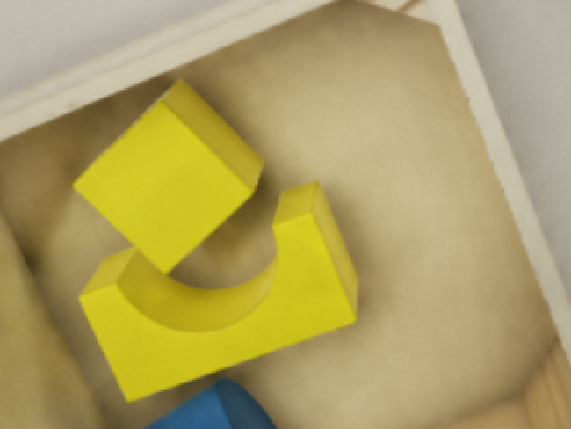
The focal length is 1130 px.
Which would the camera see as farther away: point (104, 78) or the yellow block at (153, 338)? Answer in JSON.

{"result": "yellow block at (153, 338)"}

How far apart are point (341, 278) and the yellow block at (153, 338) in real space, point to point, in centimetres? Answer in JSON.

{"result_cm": 4.7}

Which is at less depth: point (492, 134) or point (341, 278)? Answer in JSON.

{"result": "point (492, 134)"}

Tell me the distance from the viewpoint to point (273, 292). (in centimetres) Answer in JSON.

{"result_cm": 27.0}

